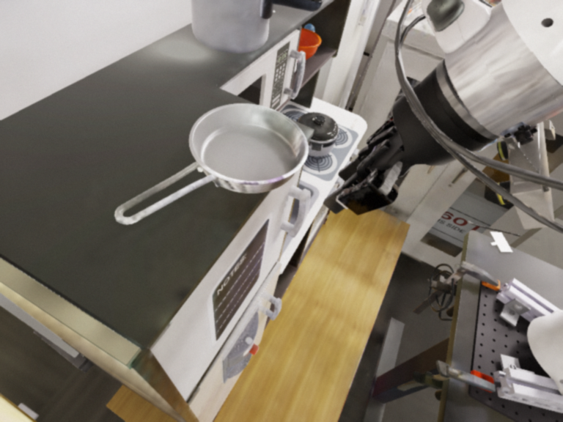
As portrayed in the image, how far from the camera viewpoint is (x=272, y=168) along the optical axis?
34.9 centimetres

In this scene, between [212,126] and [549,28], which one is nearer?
[549,28]

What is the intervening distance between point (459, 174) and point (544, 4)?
4.154 feet

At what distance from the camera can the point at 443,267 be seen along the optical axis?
174.8 cm

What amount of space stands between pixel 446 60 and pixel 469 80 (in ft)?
0.088

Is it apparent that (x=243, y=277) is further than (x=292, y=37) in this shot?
No

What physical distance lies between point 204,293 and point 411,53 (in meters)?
1.167

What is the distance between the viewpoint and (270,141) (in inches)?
14.72

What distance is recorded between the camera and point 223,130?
0.371 m

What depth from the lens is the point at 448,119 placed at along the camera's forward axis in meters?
0.243

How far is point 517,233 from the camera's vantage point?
4.620 ft

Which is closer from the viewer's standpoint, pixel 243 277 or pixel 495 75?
pixel 495 75

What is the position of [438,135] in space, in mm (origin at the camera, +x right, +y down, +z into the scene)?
(102, -49, 209)

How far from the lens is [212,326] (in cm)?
38.8

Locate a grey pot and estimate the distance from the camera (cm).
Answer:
(314,147), 86.9 cm

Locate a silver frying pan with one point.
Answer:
(222, 149)

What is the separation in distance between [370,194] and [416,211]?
1422mm

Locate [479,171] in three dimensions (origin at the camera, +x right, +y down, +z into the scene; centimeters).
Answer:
(12.4, -2.5, 20.2)

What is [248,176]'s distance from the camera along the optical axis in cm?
33.6

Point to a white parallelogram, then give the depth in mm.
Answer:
(499,237), 901 mm

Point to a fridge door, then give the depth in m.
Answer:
(204,405), 0.604 m
